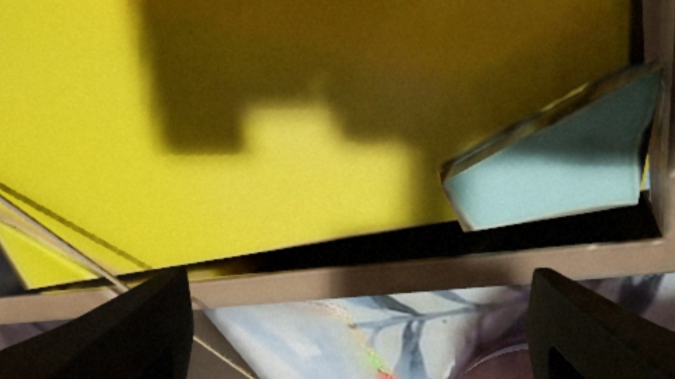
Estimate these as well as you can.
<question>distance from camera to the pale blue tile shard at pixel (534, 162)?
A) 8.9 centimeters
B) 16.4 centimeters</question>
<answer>B) 16.4 centimeters</answer>
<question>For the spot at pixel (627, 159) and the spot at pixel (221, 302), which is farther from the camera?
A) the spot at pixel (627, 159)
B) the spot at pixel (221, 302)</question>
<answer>B) the spot at pixel (221, 302)</answer>
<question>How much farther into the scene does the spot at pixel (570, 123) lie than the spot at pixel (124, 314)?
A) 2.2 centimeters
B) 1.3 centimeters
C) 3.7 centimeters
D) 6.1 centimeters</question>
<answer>D) 6.1 centimeters</answer>
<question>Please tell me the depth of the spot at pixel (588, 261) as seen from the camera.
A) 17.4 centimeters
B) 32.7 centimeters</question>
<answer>A) 17.4 centimeters</answer>
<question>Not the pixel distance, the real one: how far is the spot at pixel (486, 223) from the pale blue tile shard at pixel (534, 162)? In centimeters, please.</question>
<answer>2.0 centimeters</answer>
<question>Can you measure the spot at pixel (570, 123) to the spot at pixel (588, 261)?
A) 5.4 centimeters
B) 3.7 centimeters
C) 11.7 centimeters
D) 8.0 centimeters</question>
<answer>B) 3.7 centimeters</answer>
